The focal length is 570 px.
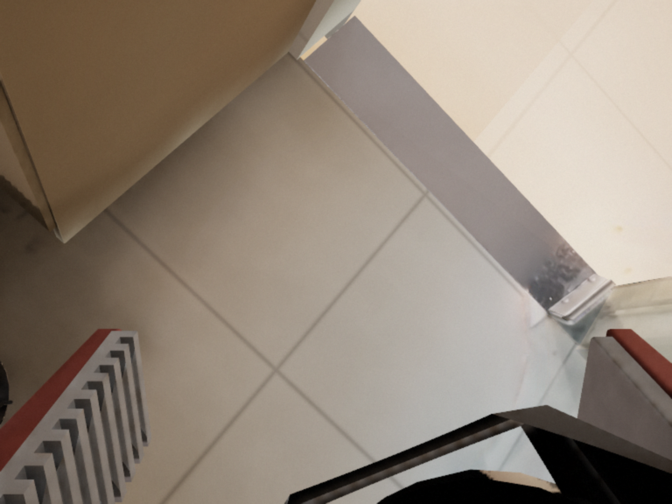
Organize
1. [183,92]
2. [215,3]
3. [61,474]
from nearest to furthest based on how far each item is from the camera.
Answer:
[61,474] → [215,3] → [183,92]

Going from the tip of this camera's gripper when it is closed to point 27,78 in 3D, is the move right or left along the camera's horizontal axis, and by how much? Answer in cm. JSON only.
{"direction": "left", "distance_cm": 22.5}

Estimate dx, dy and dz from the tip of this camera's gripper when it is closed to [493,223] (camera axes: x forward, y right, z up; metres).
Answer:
(1.074, 0.319, 0.080)

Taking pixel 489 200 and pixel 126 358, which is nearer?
pixel 126 358

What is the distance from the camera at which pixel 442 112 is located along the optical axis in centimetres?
117.4

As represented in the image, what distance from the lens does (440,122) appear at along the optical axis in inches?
45.97

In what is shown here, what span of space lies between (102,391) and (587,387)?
0.07 meters

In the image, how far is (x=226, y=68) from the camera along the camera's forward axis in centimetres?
81.5

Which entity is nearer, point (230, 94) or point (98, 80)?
point (98, 80)

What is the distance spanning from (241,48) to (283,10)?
0.277 feet

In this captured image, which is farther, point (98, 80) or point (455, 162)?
point (455, 162)

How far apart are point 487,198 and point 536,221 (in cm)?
12.7

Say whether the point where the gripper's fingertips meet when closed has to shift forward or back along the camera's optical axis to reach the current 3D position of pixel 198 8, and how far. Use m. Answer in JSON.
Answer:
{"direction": "forward", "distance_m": 0.464}

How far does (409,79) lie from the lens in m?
1.16

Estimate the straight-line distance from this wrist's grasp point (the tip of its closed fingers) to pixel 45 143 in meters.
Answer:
0.52

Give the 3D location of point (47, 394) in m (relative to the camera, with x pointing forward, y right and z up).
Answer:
(0.072, -0.037, -0.018)

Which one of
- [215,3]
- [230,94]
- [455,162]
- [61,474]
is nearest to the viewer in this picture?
[61,474]

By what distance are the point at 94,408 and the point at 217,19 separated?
0.62 meters

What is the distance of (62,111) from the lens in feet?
1.63

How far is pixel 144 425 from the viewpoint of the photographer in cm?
9.1

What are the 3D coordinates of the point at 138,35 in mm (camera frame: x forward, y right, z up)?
(497, -172, 189)

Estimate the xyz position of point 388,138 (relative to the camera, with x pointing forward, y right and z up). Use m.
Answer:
(1.116, 0.104, 0.222)

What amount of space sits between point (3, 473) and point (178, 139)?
916 millimetres

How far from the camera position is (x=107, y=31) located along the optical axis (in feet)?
1.47

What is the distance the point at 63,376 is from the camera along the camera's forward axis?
76 mm

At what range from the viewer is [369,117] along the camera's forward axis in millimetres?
1109

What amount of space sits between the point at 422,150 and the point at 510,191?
0.22 metres
